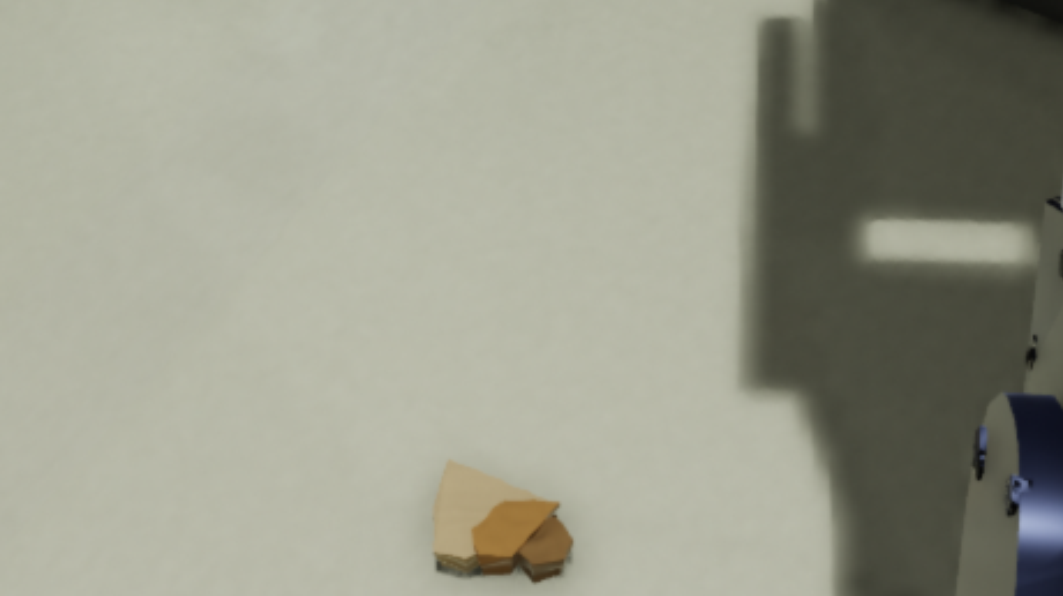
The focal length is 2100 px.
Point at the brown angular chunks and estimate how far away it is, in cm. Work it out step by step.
Pixel: (470, 525)
Edge pixels: (432, 507), (568, 553)
Apparent size = sqrt((568 - 432)^2 + (553 - 507)^2) = 144 px
Actual size: about 3.3 cm
Depth = focal length * actual size / apparent size = 2100 * 3.3 / 144 = 48.1 cm
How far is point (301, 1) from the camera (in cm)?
58.0
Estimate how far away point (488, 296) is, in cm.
51.6
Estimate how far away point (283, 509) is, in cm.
48.7
